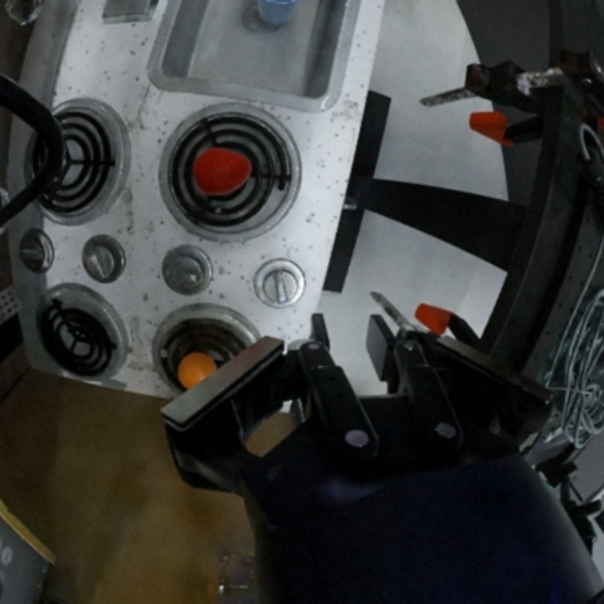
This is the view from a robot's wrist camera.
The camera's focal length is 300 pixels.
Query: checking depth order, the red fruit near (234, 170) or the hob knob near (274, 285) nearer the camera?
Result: red fruit
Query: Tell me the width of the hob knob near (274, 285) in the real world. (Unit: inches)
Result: 1.3
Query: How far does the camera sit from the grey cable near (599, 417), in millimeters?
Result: 171
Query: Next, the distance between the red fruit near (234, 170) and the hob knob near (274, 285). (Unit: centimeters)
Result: 12.2
